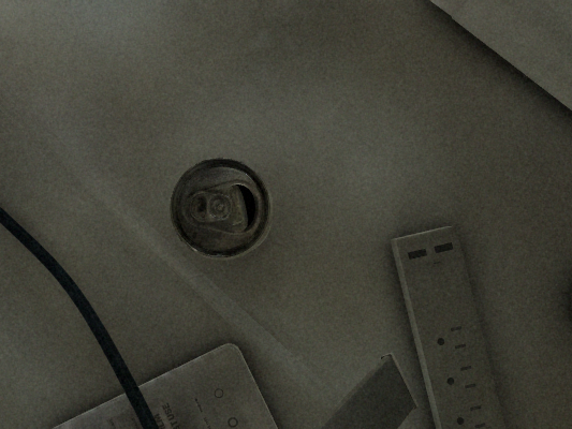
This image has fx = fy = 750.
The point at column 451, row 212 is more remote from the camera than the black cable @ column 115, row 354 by 0.10 meters.
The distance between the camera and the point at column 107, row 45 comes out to 0.56 meters.
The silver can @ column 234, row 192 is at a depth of 0.41 meters.
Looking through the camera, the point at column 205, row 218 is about 0.40 meters away.
